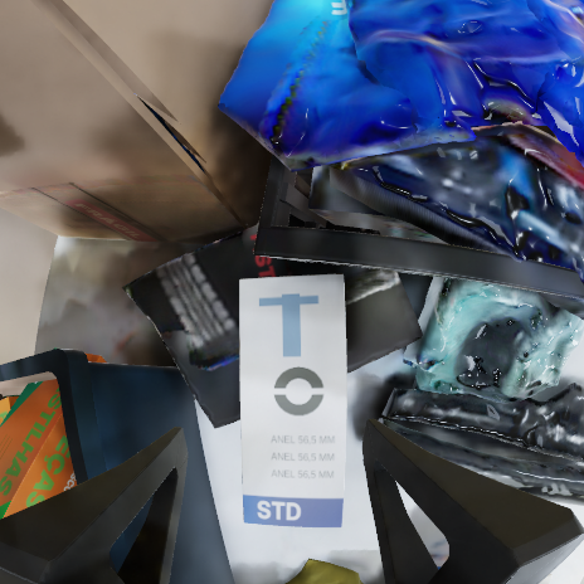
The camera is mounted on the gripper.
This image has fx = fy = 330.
The in-plane displacement between the gripper axis and the small white box seen at (291, 329) amounts to 0.8 cm right and 1.9 cm up.
The gripper's vertical error to the black plastic roll seen at (553, 436), expressed in its own frame, is 5.6 cm down.
The off-center distance of the black plastic basket seen at (306, 242) from the gripper centerline is 1.1 cm right.
Horizontally, the black plastic roll seen at (553, 436) is offset from the gripper to the right.
The off-center distance of the spot at (330, 149) from the gripper centerline is 1.7 cm right.
